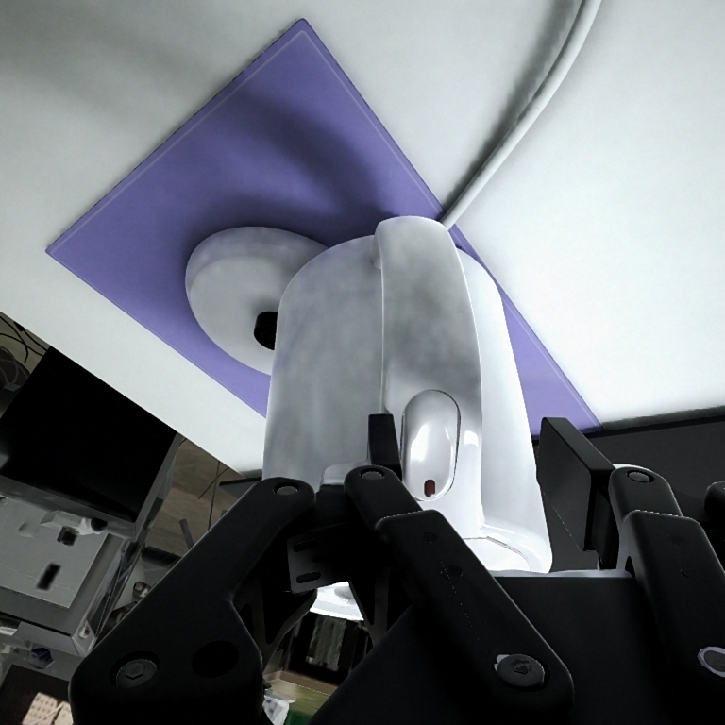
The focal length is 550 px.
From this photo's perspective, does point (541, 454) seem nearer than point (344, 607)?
Yes

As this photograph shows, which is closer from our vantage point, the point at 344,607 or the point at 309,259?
the point at 344,607

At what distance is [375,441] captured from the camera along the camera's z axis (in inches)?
5.72

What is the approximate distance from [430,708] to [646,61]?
236mm

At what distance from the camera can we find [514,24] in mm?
212

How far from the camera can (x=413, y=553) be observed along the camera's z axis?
8.8 cm

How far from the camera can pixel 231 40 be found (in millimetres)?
242

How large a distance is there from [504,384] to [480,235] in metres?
0.092

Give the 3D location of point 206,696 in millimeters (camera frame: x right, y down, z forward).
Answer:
(-19, 41, 68)

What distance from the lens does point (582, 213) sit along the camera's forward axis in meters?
0.269

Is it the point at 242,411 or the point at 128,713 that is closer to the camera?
the point at 128,713

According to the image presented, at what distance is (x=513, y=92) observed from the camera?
0.232 meters

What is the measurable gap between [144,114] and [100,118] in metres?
0.028

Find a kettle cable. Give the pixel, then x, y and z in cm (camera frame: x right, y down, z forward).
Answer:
(535,102), at (7.0, -10.4, 22.1)

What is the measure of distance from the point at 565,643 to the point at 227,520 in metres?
0.061

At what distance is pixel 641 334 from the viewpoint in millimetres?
321

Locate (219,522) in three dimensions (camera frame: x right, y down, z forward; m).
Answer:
(-0.027, 0.030, 0.103)

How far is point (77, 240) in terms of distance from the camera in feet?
1.204
